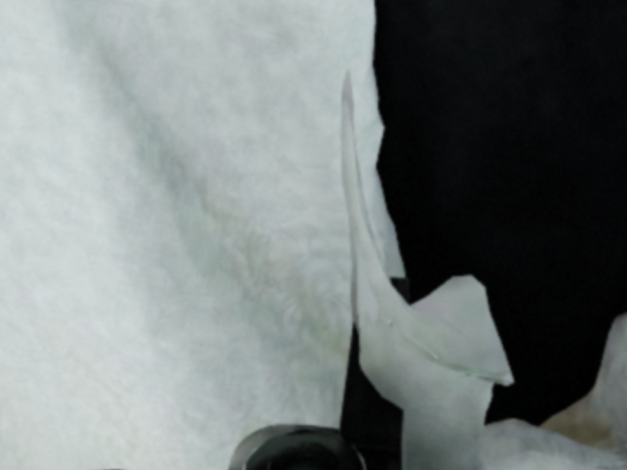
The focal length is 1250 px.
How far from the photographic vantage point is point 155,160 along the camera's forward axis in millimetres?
184

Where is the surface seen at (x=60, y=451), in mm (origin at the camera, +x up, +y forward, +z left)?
(-36, 215, 42)

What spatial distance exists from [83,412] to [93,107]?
0.058 meters

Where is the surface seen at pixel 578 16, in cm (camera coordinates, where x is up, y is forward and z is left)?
(3.2, 18.1, -3.9)

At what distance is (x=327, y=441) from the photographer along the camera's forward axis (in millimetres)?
123

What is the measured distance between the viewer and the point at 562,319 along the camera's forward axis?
0.219 m

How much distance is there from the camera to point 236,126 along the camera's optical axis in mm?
189

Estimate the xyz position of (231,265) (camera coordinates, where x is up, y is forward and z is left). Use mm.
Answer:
(-5, 194, 13)

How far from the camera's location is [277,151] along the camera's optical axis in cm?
19.1

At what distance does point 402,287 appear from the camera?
159mm

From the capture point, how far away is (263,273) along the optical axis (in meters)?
0.200

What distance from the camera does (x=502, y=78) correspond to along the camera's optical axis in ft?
0.631

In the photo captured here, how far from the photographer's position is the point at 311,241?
0.659ft

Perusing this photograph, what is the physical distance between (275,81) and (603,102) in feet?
0.166

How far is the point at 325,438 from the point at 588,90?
0.088 m
